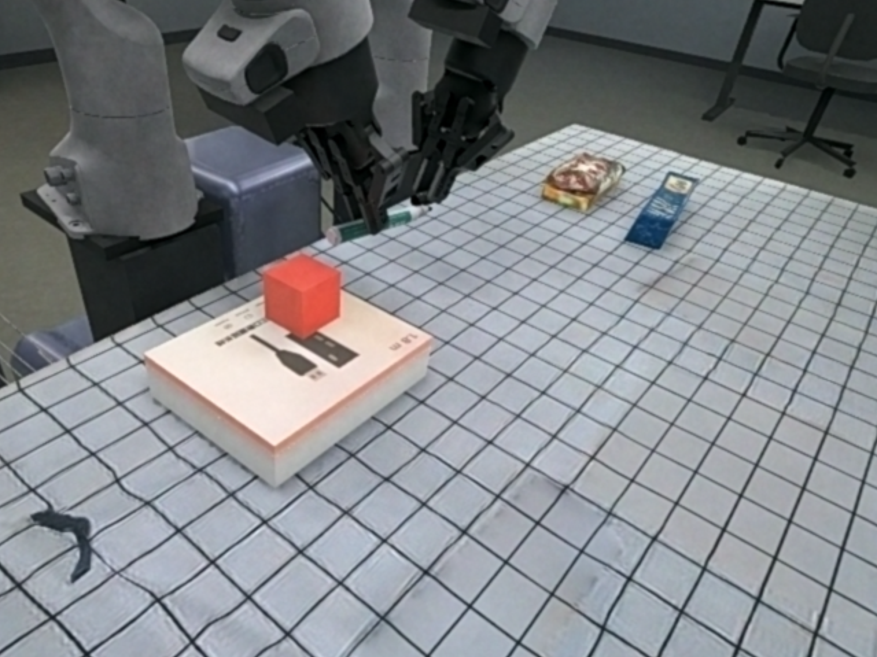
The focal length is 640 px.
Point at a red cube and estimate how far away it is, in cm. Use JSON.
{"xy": [297, 284], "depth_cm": 54.7}
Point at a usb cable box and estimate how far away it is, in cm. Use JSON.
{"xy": [214, 425], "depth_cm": 51.0}
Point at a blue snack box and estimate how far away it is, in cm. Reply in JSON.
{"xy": [675, 194], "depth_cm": 93.6}
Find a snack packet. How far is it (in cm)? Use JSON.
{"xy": [579, 178], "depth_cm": 96.6}
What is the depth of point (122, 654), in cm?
38.3
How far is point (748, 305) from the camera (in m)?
0.78
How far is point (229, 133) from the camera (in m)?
1.03
